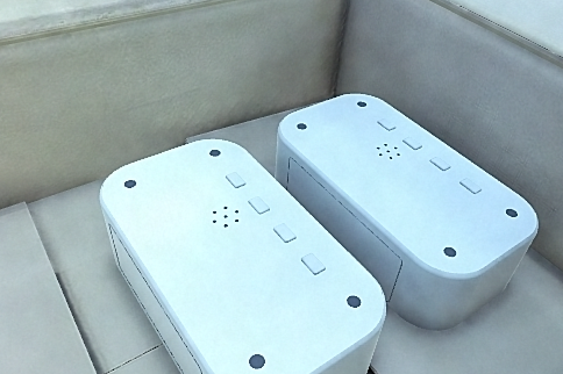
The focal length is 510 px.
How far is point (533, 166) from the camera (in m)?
0.264
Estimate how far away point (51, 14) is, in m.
0.236
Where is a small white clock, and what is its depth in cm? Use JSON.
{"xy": [218, 311], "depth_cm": 18.6}
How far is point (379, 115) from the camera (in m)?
0.290
